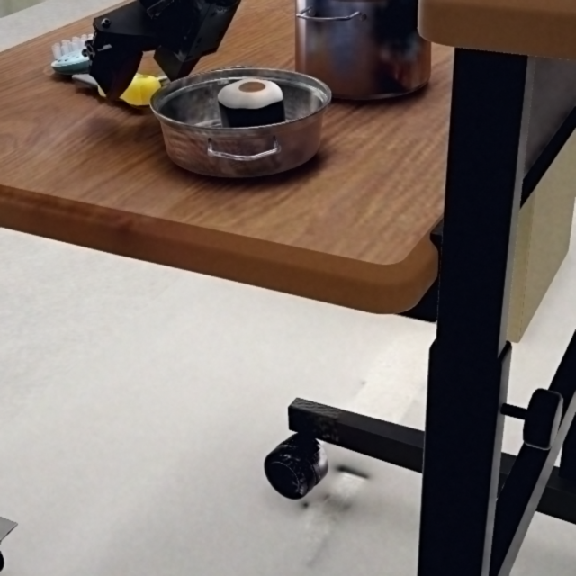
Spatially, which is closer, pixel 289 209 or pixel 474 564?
pixel 289 209

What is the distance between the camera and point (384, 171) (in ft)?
1.770

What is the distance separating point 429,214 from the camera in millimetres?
492

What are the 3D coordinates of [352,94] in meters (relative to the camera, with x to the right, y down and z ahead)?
(0.041, -0.123, 0.632)

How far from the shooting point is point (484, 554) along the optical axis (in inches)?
21.76

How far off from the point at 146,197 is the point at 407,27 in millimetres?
212

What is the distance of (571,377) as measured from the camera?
863mm

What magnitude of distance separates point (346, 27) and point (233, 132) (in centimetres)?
14.3

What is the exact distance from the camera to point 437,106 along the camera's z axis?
62.5cm

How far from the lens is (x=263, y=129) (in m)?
0.513

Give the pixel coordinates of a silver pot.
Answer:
[193,126]

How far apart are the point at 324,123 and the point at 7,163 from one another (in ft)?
0.619

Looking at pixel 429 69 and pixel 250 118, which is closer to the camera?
pixel 250 118

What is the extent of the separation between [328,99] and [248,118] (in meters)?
0.045

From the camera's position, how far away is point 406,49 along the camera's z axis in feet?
2.047

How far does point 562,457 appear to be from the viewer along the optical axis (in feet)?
3.570

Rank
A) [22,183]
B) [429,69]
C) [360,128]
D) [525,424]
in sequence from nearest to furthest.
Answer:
[525,424]
[22,183]
[360,128]
[429,69]

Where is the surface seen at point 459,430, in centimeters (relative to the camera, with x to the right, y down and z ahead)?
(8.9, 7.4, 51.3)
